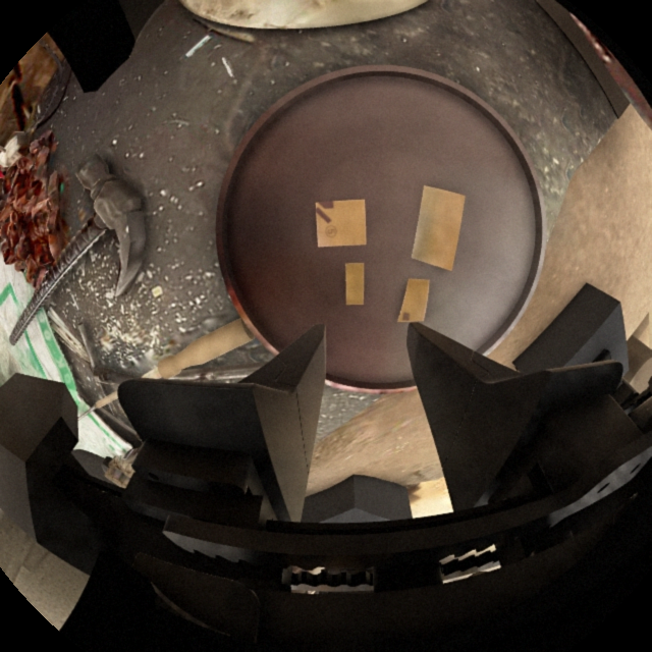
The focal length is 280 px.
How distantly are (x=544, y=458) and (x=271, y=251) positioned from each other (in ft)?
0.505

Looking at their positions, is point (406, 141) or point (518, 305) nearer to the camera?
point (406, 141)

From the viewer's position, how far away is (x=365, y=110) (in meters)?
0.116

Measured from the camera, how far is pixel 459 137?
119 mm

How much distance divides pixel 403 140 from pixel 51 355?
37.5cm

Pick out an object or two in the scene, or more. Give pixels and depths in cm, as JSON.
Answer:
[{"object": "flat tan rectangle", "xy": [437, 220], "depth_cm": 14.9}, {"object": "maroon round disc", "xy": [363, 130], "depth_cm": 12.5}, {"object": "hammer", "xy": [116, 204], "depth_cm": 13.1}]

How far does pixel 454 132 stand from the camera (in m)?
0.118

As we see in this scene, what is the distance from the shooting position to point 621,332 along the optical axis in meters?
0.189

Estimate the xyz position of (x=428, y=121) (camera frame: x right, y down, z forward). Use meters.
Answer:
(0.056, -0.112, 0.117)

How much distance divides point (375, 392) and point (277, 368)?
129 millimetres

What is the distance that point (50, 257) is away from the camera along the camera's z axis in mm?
154

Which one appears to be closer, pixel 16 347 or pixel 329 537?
pixel 329 537

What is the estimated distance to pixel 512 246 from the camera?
0.475 feet

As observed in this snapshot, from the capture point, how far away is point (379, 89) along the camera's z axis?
10.9cm

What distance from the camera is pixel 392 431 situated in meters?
0.297

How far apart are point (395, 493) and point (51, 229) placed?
54.9 centimetres

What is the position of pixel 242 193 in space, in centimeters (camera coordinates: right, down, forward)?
(-4.5, -7.3, 13.7)

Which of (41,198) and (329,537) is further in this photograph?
(41,198)
